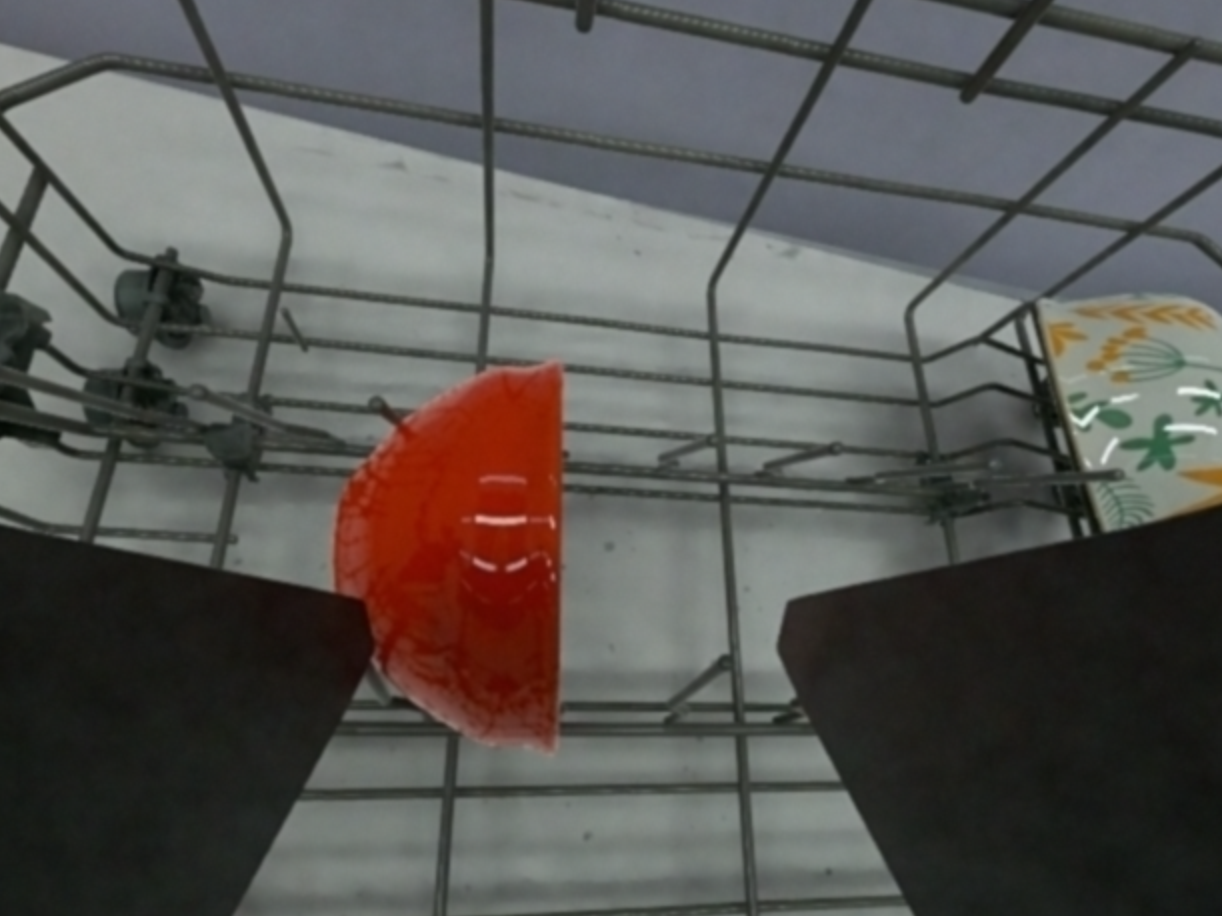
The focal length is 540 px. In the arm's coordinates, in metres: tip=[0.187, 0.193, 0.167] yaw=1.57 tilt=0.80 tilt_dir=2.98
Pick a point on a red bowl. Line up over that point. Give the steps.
Red bowl: at (419, 533)
Going straight down, the gripper lands at: (532, 649)
Offset right in the image: about -0.031 m
Offset up in the image: about 0.021 m
Image right, in the arm's axes = (cos(yaw), sin(yaw)) = (cos(1.57), sin(1.57)) = (0.001, 1.000)
Image up, in the arm's axes = (-sin(yaw), cos(yaw)) = (-1.000, 0.001)
Move = offset right * image right + offset up * image up = -0.031 * (0.001, 1.000) + 0.021 * (-1.000, 0.001) = (-0.021, -0.031) m
Target = tip + move = (0.187, 0.193) + (-0.021, -0.031) = (0.166, 0.162) m
Distance to move = sqrt((-0.021)^2 + (-0.031)^2) = 0.037 m
Already lined up (within 0.02 m)? 0.037 >= 0.02, so no
